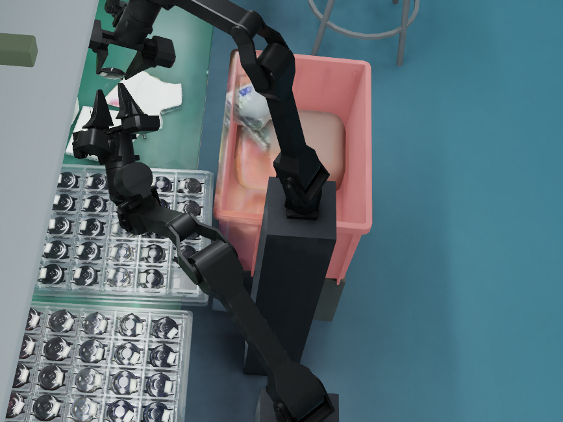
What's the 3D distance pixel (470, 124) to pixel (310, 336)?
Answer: 0.95 meters
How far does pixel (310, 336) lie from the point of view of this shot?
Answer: 2.46 meters
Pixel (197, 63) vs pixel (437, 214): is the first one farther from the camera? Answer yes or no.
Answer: no
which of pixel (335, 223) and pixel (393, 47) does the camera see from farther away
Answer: pixel (393, 47)
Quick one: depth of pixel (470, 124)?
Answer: 2.92 meters
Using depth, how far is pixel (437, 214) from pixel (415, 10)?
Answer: 0.72 meters
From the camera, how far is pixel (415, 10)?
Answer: 2.95 meters
